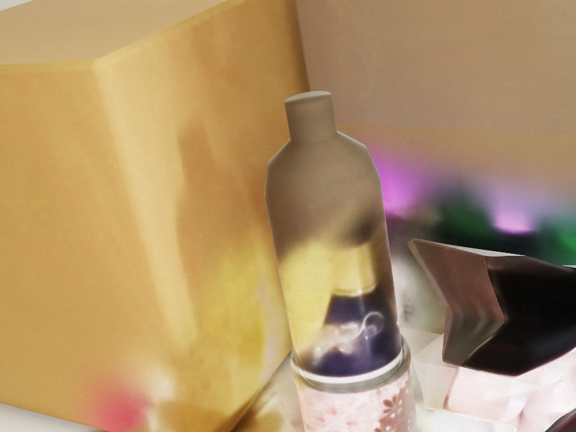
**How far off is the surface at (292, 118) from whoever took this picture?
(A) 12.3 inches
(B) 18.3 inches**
B

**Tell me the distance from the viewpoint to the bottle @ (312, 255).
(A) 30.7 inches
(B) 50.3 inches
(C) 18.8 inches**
C

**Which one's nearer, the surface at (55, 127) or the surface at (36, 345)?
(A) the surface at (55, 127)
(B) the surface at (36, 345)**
A

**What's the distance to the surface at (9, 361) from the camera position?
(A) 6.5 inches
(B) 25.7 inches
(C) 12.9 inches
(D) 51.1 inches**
B

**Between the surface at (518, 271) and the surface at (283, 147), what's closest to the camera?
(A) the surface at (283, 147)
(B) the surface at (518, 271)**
B

